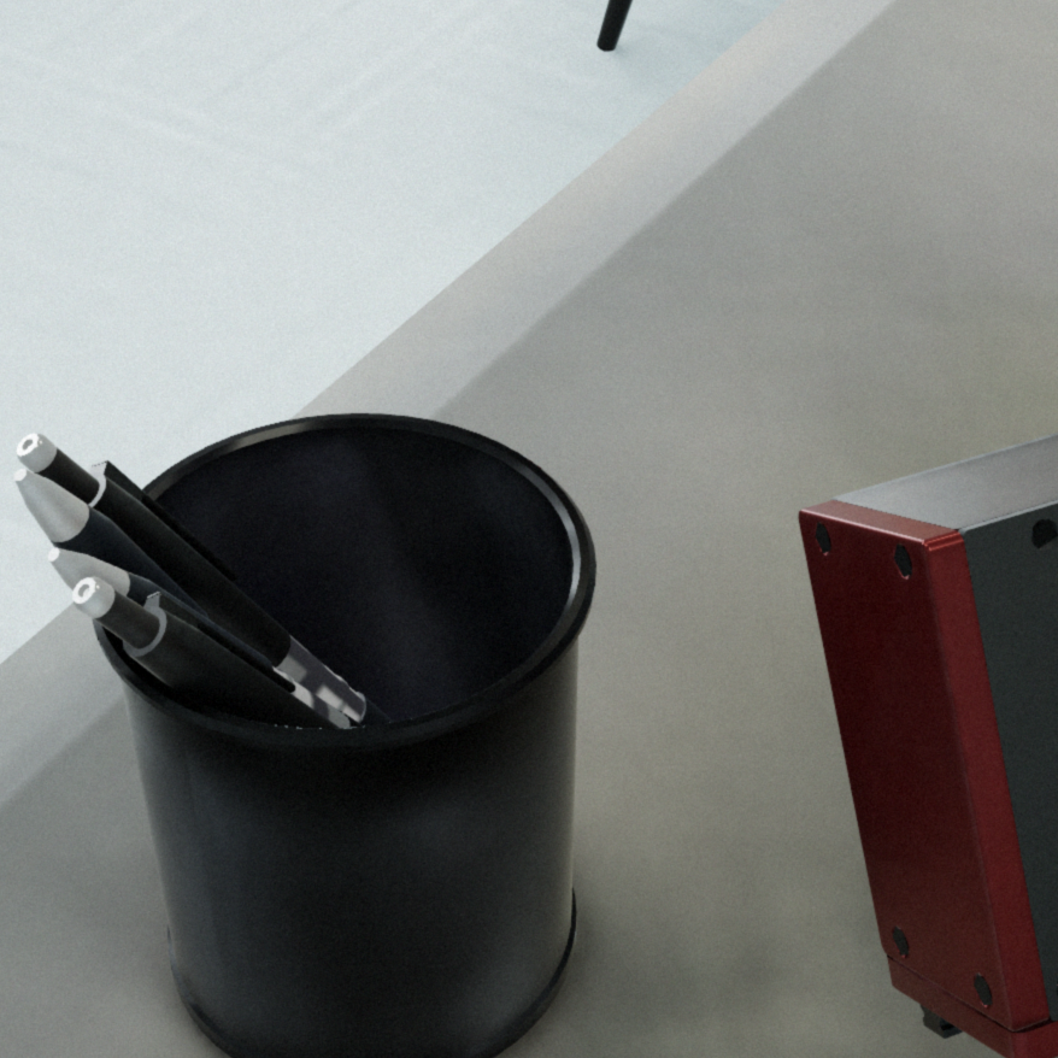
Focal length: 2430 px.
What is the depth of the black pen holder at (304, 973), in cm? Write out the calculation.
Actual size ~ 7.9 cm
Edges: (132, 741), (575, 765)
Size in the image = sqrt((575 - 132)**2 + (765 - 741)**2) = 444 px
Distance from the camera = focal length * actual size / size in the image = 2430 * 7.9 / 444 = 43.2 cm
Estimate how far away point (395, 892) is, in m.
0.426
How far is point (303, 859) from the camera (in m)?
0.419
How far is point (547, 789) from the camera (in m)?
0.438
